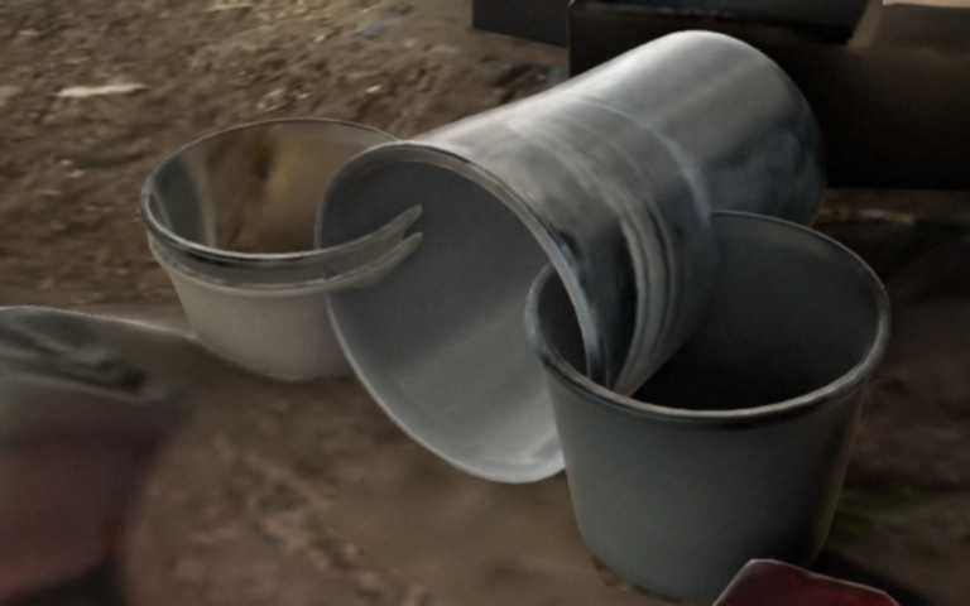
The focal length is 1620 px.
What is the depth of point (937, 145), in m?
0.688
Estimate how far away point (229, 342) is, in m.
0.624
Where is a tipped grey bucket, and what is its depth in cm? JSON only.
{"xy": [656, 159], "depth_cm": 55.8}
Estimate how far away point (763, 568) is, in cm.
49.3
